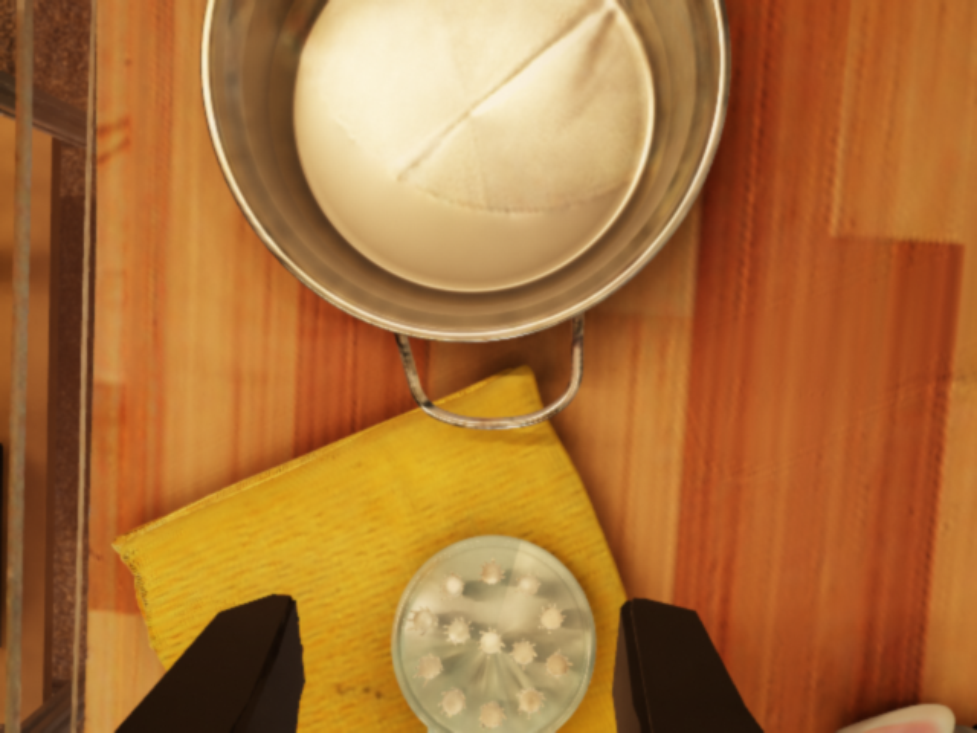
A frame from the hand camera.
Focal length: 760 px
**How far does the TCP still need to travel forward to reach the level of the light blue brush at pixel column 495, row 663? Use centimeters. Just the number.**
1.5

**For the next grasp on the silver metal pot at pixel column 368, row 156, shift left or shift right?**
left

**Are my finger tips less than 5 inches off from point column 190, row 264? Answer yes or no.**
Yes.

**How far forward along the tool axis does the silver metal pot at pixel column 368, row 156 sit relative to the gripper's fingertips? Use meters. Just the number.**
0.087

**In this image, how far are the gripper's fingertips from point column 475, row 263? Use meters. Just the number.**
0.081

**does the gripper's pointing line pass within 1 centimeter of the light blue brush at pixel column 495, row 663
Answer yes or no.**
No.

